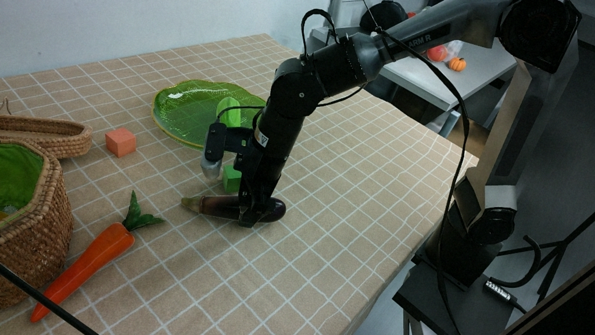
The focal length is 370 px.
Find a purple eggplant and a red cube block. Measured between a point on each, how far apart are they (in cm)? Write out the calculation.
Purple eggplant: pixel (227, 207), depth ~ 57.5 cm
Red cube block: pixel (122, 142), depth ~ 62.8 cm
Difference in the image plane ~ 21.6 cm
Depth difference = 62.8 - 57.5 = 5.3 cm
Distance = sqrt(difference in the image plane**2 + depth difference**2) = sqrt(21.6**2 + 5.3**2) = 22.2 cm
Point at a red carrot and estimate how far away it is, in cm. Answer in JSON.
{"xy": [65, 286], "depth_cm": 43.3}
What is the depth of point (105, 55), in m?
0.890
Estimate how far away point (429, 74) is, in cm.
134.8
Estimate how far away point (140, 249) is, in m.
0.519
